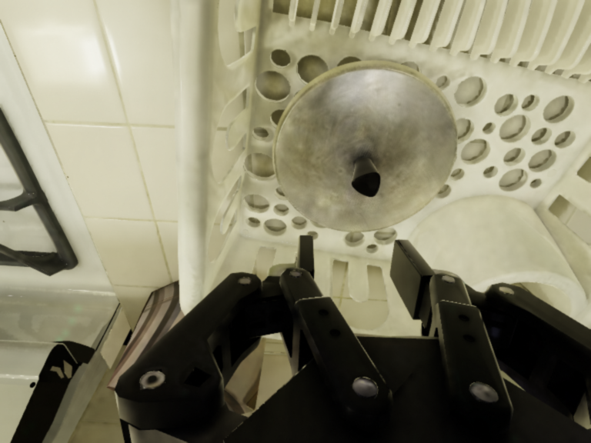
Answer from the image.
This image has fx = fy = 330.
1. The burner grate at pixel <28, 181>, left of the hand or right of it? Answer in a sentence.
Relative to the gripper, the burner grate is on the left.
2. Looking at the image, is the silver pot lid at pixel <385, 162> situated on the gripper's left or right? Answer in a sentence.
To line up with the silver pot lid, the gripper must shift right.
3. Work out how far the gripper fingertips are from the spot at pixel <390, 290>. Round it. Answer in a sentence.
The spot at pixel <390, 290> sits 19 cm from the gripper's fingertips.
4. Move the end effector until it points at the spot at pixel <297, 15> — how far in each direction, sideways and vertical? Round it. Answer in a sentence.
The gripper is lined up with the spot at pixel <297, 15> once it moves 3 cm left and 13 cm up.
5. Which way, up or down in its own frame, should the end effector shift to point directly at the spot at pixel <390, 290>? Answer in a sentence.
In gripper coordinates, pointing straight at the spot at pixel <390, 290> requires the gripper to move down.
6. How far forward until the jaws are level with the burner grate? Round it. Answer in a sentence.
The gripper's remaining advance to be level with the burner grate is 19 cm.
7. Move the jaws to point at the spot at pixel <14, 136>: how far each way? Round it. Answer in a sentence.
In the wrist camera view, aligning the jaws with the spot at pixel <14, 136> takes a move of 31 cm left and 4 cm up.
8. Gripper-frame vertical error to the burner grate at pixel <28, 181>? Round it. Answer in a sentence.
The gripper's vertical error to the burner grate at pixel <28, 181>, expressed in its own frame, is 1 cm down.
